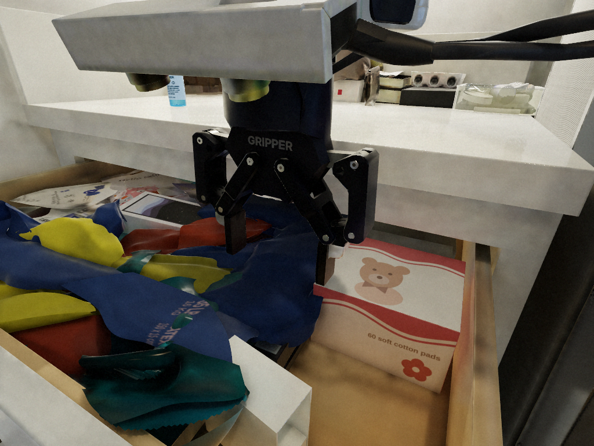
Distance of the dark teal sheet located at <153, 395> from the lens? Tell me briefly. 7.7 inches from the camera.
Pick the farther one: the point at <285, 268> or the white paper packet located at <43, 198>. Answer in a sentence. That would be the white paper packet located at <43, 198>.
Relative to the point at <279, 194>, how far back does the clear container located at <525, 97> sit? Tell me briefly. Roughly 12.9 inches farther from the camera.
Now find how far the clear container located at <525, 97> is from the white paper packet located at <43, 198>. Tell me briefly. Straight line: 33.7 inches.
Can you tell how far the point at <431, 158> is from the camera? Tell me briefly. Looks like 11.4 inches.
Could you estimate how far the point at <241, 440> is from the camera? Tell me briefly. Looks like 8.5 inches.
